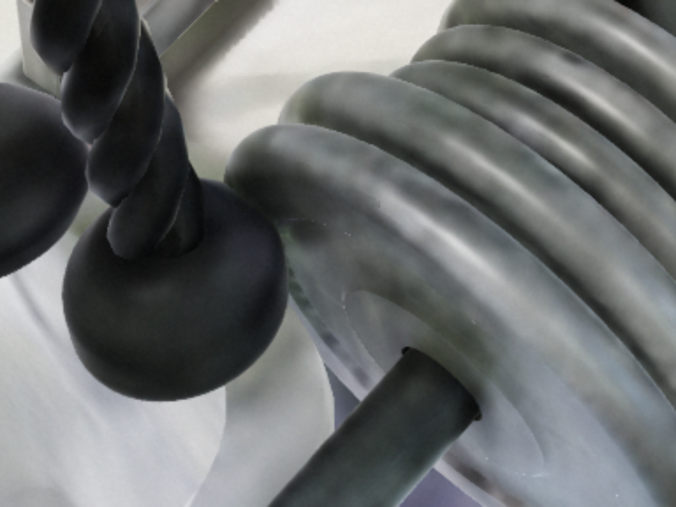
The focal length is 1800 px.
In camera coordinates, the weight rack near 363,455 has a depth of 45 cm.
The camera sees the point at 502,92 at a depth of 44 cm.
The point at 240,37 has a depth from the camera of 108 cm.
The point at 419,470 and the point at 36,286 differ in depth, and the closer of them is the point at 419,470.
The point at 344,271 is at a depth of 47 cm.
The scene depth at the point at 280,141 is 44 cm.
